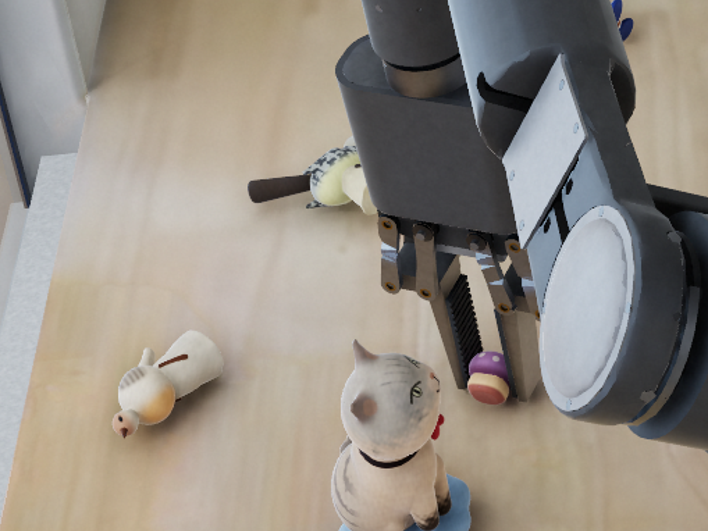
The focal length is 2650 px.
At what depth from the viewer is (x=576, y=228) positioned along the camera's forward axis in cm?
89.6

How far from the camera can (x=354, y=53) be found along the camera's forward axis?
4.022 ft

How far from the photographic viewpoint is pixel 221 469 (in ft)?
4.349

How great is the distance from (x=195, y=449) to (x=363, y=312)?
13.1 cm

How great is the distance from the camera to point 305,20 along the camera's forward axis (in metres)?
1.660

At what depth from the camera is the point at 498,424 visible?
1323 mm

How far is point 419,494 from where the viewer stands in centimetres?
121.5

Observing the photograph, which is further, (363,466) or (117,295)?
(117,295)

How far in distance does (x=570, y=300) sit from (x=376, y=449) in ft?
1.062

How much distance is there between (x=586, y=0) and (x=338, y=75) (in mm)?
271

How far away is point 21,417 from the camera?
1.449 metres

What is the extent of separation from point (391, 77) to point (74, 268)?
34.6 centimetres

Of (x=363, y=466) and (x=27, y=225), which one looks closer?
(x=363, y=466)

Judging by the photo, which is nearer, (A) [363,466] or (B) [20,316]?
(A) [363,466]

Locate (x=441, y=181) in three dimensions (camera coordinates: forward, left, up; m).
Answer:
(1.225, -0.041, 0.039)

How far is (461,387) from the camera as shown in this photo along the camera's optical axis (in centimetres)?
134.3

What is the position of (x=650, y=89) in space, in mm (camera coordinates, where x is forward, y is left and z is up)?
(1543, -173, 103)
